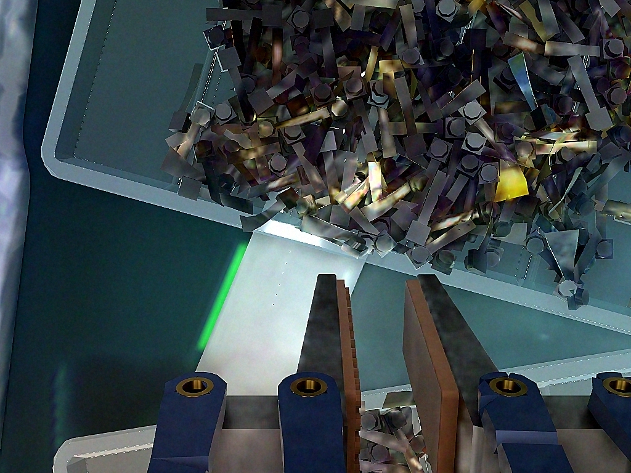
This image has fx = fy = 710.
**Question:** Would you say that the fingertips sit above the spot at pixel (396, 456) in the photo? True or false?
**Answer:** True

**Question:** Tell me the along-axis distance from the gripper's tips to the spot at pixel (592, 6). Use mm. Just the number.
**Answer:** 111

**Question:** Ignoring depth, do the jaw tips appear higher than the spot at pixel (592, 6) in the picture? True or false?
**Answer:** False

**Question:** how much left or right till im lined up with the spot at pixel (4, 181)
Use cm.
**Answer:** left: 14.3

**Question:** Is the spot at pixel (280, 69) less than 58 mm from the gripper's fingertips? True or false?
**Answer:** False

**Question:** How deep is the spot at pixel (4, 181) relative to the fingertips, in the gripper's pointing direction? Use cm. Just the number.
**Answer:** 12.5

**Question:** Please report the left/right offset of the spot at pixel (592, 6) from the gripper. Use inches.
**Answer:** right: 3.3

